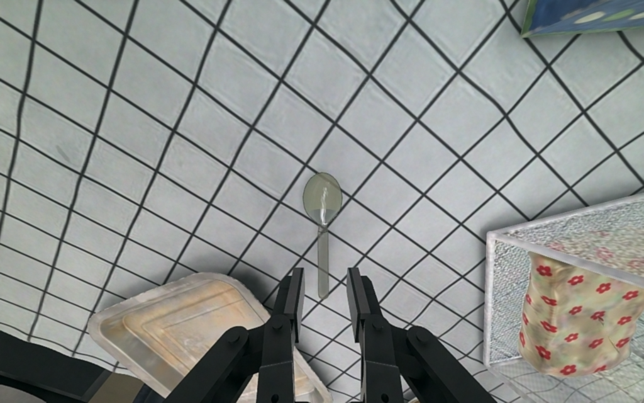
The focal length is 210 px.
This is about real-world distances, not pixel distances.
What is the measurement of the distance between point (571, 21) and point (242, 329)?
233 mm

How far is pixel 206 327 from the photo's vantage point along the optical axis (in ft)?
0.757

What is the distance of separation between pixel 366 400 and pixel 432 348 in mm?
38

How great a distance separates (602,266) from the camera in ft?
0.411

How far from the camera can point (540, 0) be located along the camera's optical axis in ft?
0.395

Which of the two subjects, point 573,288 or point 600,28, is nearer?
point 600,28

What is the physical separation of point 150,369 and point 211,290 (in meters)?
0.138

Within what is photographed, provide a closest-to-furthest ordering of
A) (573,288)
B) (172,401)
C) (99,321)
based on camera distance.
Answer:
(172,401) < (573,288) < (99,321)

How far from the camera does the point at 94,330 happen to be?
212mm

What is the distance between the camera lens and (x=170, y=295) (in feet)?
0.678

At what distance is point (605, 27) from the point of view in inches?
4.92

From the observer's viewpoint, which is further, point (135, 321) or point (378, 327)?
point (135, 321)

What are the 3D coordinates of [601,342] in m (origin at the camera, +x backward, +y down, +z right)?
(-0.196, 0.131, 0.261)

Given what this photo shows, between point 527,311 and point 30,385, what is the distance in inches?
23.91

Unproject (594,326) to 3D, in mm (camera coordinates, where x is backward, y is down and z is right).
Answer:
(-188, 112, 244)

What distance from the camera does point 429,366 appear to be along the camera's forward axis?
82 millimetres

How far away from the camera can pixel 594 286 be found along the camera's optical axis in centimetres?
16.9
